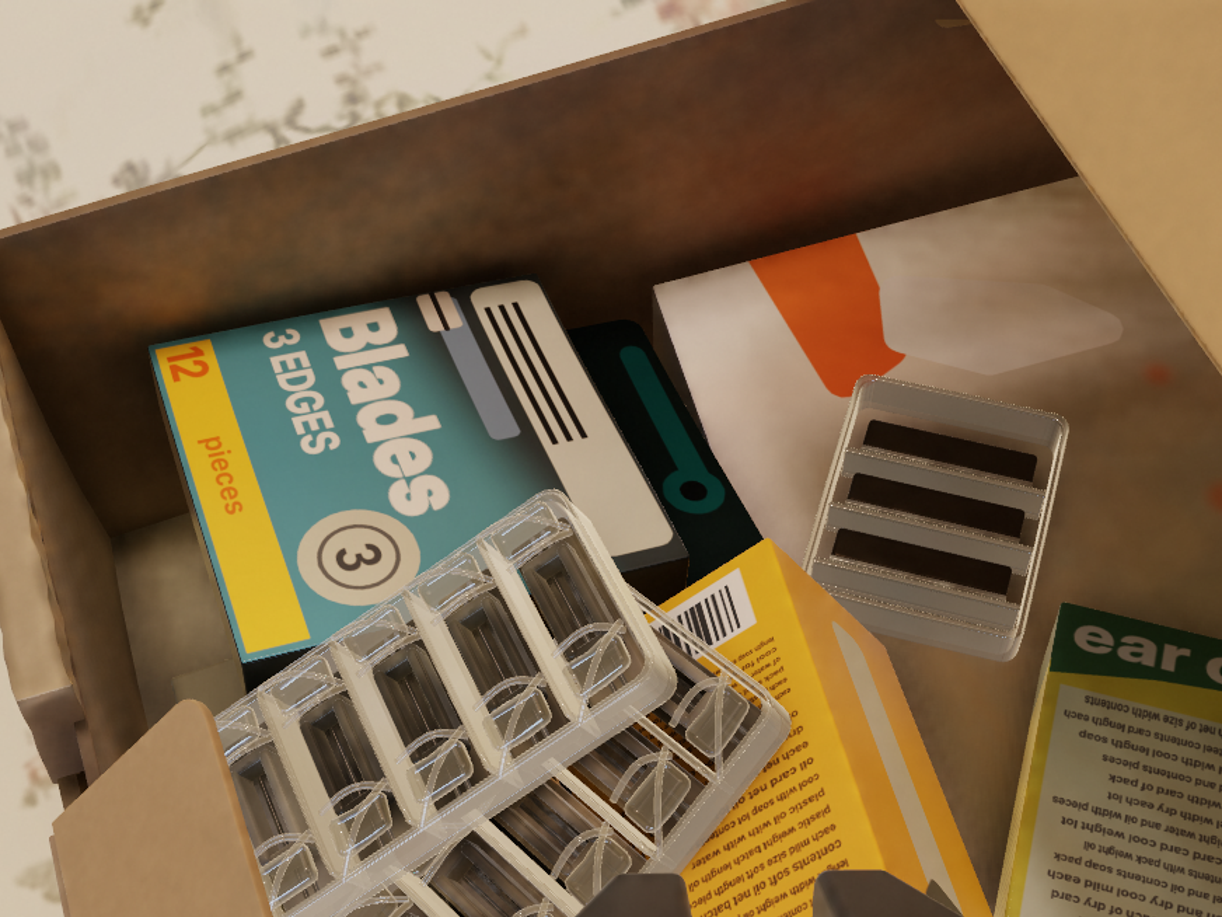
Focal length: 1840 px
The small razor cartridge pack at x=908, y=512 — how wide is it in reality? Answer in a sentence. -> A gripper closing on the small razor cartridge pack at x=908, y=512 needs an opening of about 4.3 cm.
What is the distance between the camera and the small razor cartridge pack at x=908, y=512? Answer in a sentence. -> The small razor cartridge pack at x=908, y=512 has a depth from the camera of 35.7 cm.
